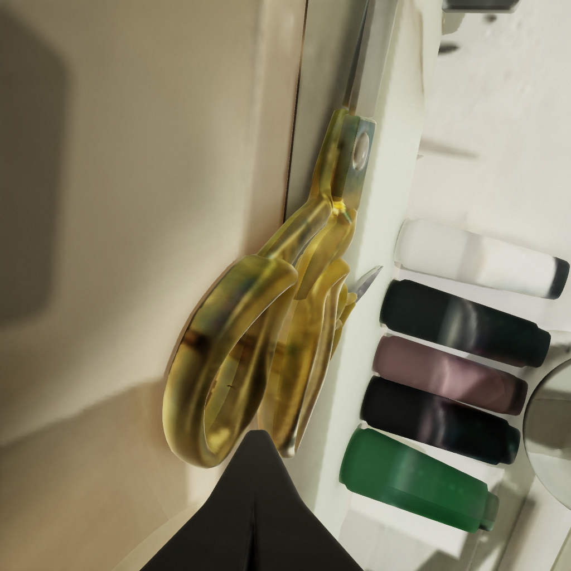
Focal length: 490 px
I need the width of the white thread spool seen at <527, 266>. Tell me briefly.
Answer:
Around 0.034m across.
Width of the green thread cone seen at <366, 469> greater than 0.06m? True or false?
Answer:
false
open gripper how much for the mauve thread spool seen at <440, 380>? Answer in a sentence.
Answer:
It measures about 0.035m.
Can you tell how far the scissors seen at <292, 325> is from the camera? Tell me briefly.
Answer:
Depth: 0.171m.
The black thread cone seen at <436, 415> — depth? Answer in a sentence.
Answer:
The camera is 0.391m from the black thread cone seen at <436, 415>.
